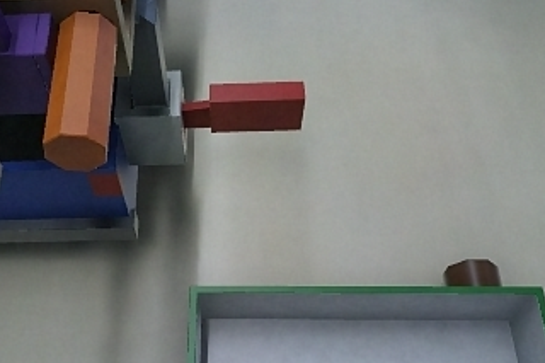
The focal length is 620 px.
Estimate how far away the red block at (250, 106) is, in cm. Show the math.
Actual size ≈ 4.6 cm
Opposite edges: (182, 109), (304, 105)
Size in pixels = sqrt((304 - 182)^2 + (109 - 105)^2) = 122 px
Distance = focal length * actual size / size in pixels = 620 * 4.6 / 122 = 23.4 cm
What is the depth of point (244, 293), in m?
0.229
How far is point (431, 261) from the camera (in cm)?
26.4
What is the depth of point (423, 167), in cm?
28.8
